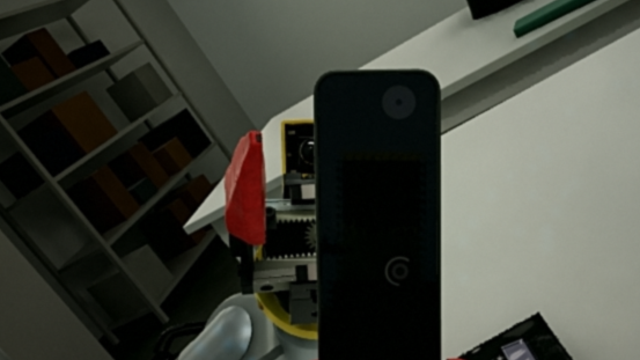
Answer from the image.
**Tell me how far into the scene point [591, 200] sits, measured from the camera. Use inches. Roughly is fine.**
18 in

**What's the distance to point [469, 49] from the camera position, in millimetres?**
1012 mm

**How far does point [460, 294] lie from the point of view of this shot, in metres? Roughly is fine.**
0.46 m

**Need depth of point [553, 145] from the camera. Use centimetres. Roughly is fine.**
58 cm

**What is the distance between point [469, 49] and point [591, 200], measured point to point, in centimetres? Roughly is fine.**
60 cm

